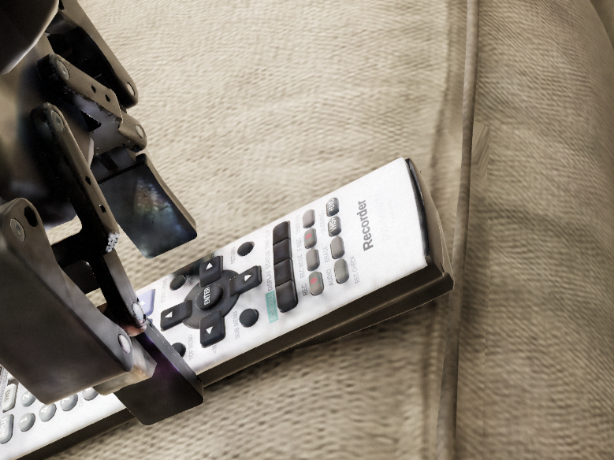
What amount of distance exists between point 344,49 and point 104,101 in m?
0.148

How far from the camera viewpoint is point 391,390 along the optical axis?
372mm

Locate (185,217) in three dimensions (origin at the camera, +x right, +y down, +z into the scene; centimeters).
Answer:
(-4.2, -0.4, 42.1)

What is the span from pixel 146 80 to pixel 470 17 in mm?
144

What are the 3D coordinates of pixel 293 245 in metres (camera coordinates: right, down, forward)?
(-0.004, 0.005, 0.392)

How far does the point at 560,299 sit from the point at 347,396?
0.093 meters

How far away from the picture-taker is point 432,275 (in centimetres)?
36.3

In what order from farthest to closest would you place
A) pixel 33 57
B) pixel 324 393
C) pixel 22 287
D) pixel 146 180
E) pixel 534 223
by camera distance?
pixel 534 223 > pixel 146 180 > pixel 324 393 > pixel 33 57 > pixel 22 287

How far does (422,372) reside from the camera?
0.375 m

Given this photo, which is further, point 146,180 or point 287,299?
point 146,180

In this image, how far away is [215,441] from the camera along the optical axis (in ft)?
1.228

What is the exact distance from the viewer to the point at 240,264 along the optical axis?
1.316 ft

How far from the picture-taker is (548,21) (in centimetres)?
53.1

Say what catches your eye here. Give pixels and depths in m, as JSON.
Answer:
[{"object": "silver remote", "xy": [326, 273], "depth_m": 0.375}]

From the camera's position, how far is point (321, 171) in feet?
1.458

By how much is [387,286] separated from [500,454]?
6.0 cm

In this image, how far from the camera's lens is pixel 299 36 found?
51.1cm

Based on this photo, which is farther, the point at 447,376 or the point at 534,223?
the point at 534,223
